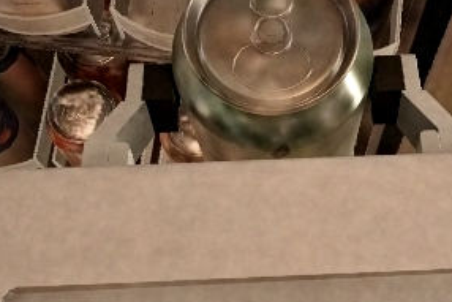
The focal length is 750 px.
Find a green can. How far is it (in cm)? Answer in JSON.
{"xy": [278, 90], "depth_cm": 22.6}
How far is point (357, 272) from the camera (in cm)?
19.8
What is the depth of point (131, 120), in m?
0.24
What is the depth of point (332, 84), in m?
0.22
